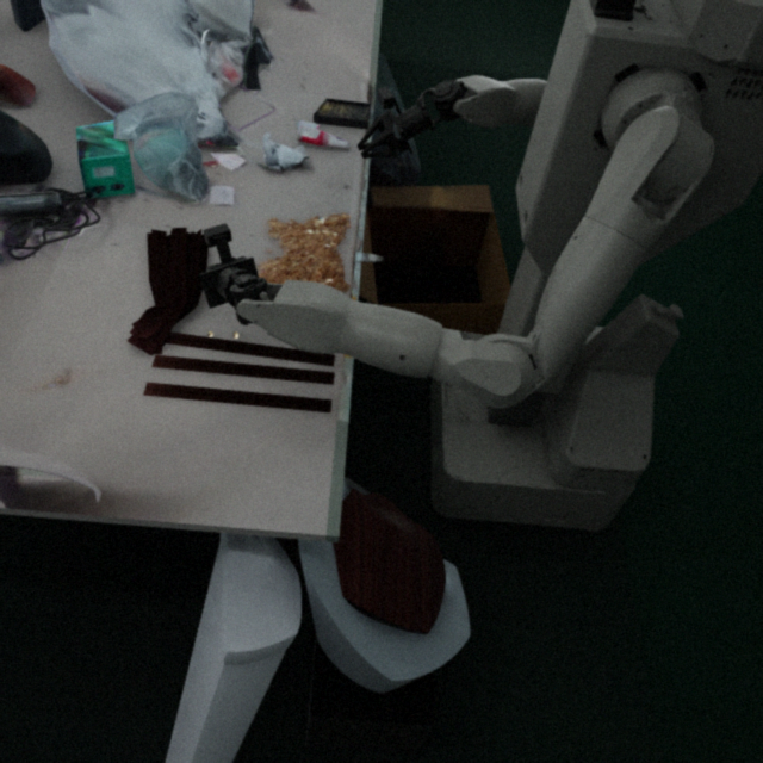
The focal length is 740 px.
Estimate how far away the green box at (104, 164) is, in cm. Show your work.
Physical size: about 16.3 cm
Edges: (99, 122), (109, 196)
Size in the image = sqrt((109 - 99)^2 + (196 - 122)^2) = 75 px
Depth = focal length * physical size / size in the image = 740 * 16.3 / 75 = 160.8 cm
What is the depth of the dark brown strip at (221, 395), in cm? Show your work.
Physical size: about 32.9 cm
Edges: (145, 388), (331, 406)
Size in the image = sqrt((331 - 145)^2 + (406 - 388)^2) = 187 px
Depth = focal length * physical size / size in the image = 740 * 32.9 / 187 = 130.2 cm
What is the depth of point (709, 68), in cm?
117.4
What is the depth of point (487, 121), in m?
1.642
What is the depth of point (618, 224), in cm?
113.1
